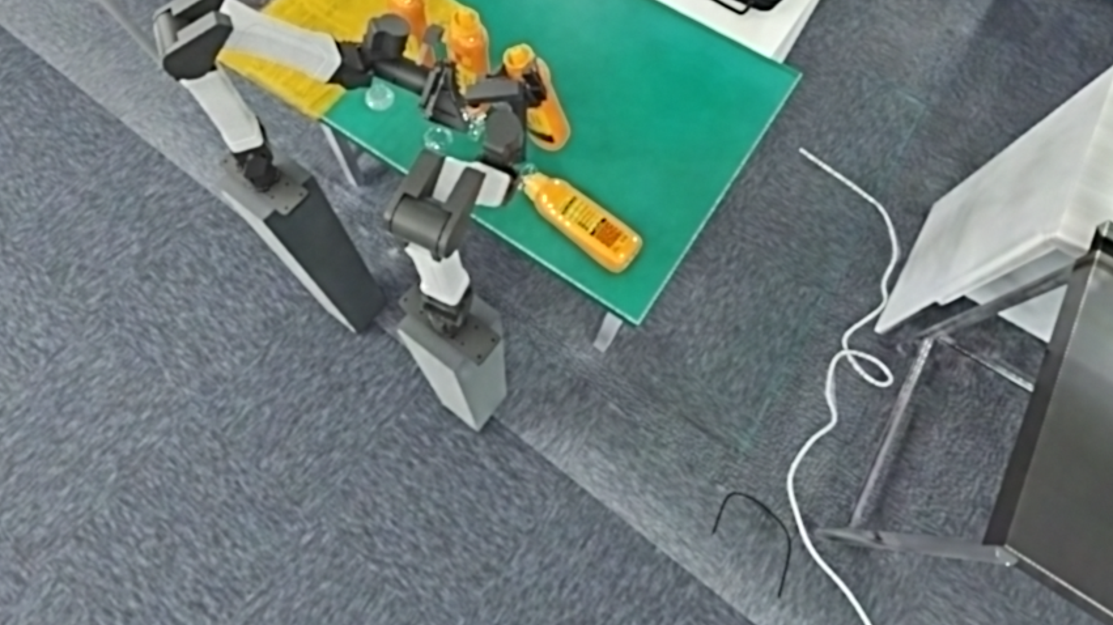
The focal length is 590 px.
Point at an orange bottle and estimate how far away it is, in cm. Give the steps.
Position in the image: (614, 253)
Edge pixels: (529, 181), (632, 258)
Span in pixels = sqrt((632 - 529)^2 + (258 - 181)^2) = 129 px
Actual span ≈ 27.2 cm
Depth = focal length * actual span / span in pixels = 590 * 27.2 / 129 = 124.4 cm
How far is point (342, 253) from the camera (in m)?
1.52
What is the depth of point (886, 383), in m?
1.91
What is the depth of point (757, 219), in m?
2.15
